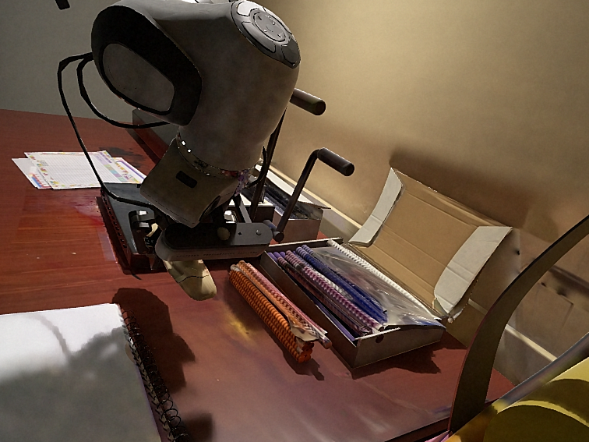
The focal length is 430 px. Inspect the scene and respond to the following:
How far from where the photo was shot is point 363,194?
1.03 meters

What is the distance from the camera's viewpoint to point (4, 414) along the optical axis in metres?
0.42

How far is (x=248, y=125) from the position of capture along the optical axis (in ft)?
1.26

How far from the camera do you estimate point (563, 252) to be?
10.21 inches

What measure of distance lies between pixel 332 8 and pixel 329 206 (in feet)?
1.70

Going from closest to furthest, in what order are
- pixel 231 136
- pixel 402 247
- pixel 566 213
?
pixel 231 136 < pixel 566 213 < pixel 402 247

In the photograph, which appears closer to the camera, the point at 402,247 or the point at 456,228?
the point at 456,228

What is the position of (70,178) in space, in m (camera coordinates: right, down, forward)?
(-0.554, -0.104, 1.064)

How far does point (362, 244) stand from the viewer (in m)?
0.92

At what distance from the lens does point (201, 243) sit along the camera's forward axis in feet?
1.41

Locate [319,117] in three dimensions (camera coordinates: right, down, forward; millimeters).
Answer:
(67, -285, 1182)

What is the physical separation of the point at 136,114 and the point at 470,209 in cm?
126.6

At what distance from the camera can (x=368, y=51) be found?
101.2cm

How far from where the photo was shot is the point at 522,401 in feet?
0.76

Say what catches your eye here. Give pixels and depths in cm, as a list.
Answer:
- dark strap [466,399]: 29.9 cm
- orange spiral coils [272,306]: 66.8 cm
- clear plastic bag [411,318]: 65.6 cm
- white planner [168,441]: 44.0 cm

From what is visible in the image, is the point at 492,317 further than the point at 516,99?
No

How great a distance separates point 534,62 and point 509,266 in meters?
0.33
